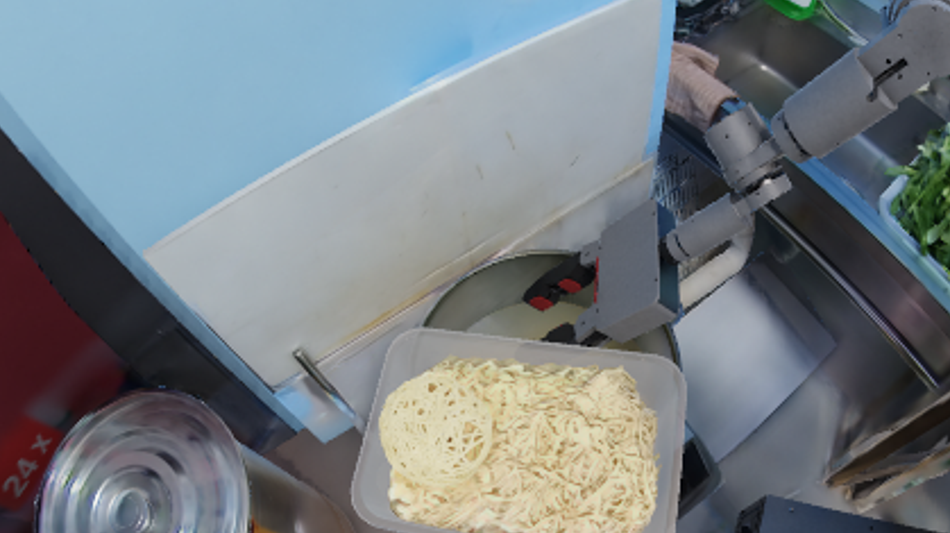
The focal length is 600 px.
The noodles at (443, 434) is at a depth of 68 cm.
To fit around the noodles at (443, 434), the fingers should spread 13 cm.
